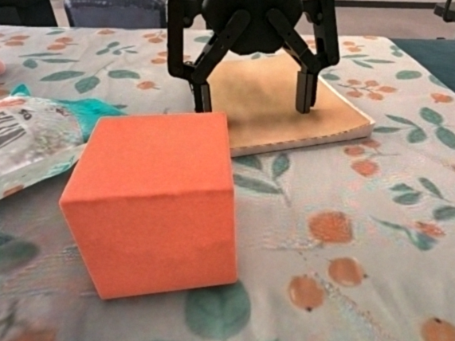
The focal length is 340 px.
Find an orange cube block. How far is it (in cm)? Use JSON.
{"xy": [171, 230], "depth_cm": 15.4}
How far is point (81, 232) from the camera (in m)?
0.145
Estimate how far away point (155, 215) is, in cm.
14.7
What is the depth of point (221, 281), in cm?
18.3
